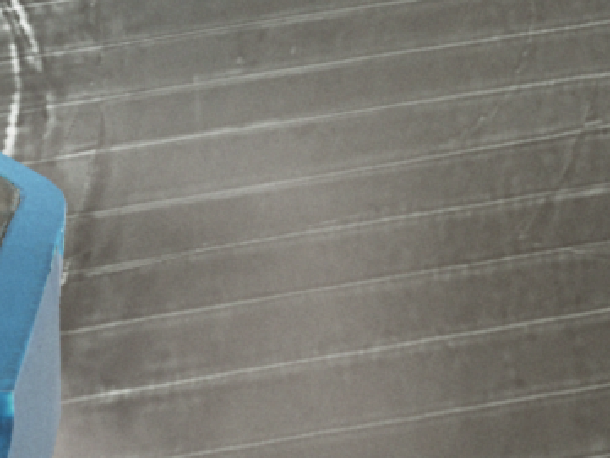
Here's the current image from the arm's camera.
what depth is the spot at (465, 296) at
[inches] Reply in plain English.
Around 10.3 inches.

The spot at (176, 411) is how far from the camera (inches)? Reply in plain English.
Its depth is about 9.6 inches.

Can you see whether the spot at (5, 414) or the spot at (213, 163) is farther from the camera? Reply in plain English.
The spot at (213, 163) is further.

